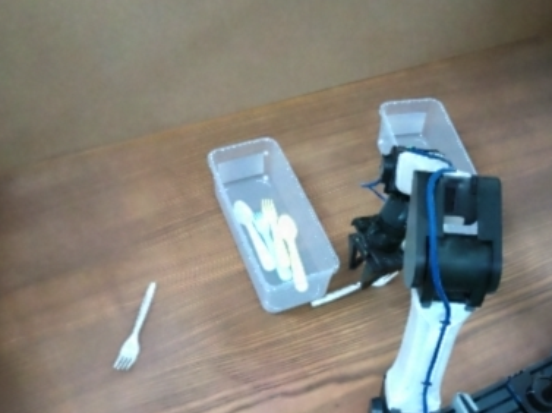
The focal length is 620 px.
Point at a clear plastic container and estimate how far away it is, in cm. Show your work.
Location: (259, 166)
Edges: (233, 238), (310, 205)
Apparent span = sqrt((310 - 233)^2 + (238 - 205)^2) = 84 px
Real span ≈ 14.8 cm
Distance = focal length * real span / apparent span = 620 * 14.8 / 84 = 109.2 cm
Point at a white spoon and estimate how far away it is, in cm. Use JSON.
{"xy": [268, 262], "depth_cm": 109.9}
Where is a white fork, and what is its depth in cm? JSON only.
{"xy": [126, 350], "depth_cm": 98.1}
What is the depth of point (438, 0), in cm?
137.7
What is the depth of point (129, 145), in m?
1.259
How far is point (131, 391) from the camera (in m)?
0.943
